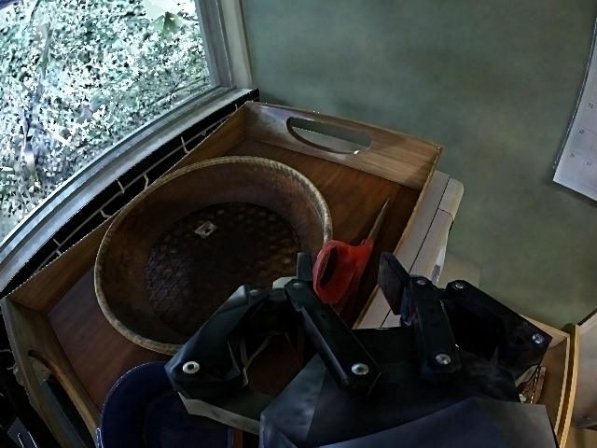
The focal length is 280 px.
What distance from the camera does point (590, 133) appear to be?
0.877ft

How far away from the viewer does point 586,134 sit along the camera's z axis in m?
0.275

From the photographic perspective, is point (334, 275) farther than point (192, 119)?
No

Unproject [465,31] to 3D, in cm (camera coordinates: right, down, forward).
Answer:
(26.4, -30.6, 32.1)

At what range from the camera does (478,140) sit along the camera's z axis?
43.4cm

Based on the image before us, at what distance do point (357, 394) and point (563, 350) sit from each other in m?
0.865

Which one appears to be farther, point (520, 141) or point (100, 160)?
point (100, 160)

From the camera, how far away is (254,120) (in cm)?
47.1

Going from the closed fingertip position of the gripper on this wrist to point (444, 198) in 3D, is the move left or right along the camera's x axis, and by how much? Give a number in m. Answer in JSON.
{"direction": "right", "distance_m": 0.177}

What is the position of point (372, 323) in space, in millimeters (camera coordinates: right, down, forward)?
(70, 94, 250)

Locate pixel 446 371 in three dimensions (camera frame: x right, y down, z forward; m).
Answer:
(0.041, 0.041, 0.064)

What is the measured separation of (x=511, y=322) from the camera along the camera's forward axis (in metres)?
0.085

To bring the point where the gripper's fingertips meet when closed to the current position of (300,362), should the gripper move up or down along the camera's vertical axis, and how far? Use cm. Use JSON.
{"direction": "down", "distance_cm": 3.0}

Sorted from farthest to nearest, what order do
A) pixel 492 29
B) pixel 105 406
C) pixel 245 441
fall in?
pixel 492 29 → pixel 245 441 → pixel 105 406

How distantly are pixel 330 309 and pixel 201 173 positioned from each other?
0.306 metres

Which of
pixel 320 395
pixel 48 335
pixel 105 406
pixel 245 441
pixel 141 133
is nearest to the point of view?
pixel 320 395

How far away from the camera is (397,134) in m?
0.352

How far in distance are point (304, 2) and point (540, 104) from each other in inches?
18.25

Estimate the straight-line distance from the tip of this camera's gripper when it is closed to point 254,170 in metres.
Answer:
0.218

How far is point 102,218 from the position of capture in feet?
1.355

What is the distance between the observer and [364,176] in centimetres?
38.9

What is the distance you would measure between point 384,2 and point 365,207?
0.358 m

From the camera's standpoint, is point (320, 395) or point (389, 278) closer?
point (320, 395)

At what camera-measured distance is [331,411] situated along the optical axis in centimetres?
6.1

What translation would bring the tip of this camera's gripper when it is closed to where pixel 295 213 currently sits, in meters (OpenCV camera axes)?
(-0.032, -0.038, 0.160)

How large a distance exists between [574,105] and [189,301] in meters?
0.622

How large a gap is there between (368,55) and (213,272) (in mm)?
452
